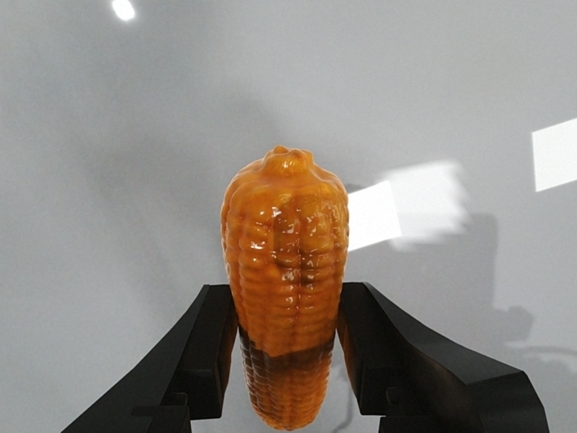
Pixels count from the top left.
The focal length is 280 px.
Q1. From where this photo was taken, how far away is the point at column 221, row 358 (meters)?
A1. 0.083 m.

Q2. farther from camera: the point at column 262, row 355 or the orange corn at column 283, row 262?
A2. The point at column 262, row 355.

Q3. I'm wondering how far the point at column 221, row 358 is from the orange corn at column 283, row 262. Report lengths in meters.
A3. 0.036 m.

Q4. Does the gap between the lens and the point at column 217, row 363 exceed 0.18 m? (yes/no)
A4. No.

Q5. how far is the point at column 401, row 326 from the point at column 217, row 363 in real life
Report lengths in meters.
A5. 0.055 m.

